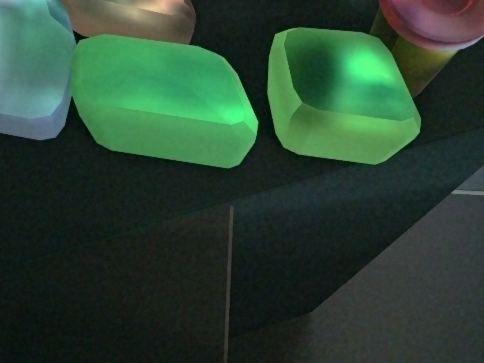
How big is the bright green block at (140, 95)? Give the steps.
Physical size: about 5.8 cm
Edge pixels: (70, 85), (254, 113)
Apparent size = sqrt((254 - 70)^2 + (113 - 85)^2) = 186 px
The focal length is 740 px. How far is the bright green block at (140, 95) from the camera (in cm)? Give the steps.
Depth = focal length * physical size / apparent size = 740 * 5.8 / 186 = 23.1 cm
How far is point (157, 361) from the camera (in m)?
0.25
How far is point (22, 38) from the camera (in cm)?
23.0
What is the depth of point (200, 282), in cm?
25.7
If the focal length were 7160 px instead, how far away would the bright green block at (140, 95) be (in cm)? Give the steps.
Depth = focal length * physical size / apparent size = 7160 * 5.8 / 186 = 223.3 cm
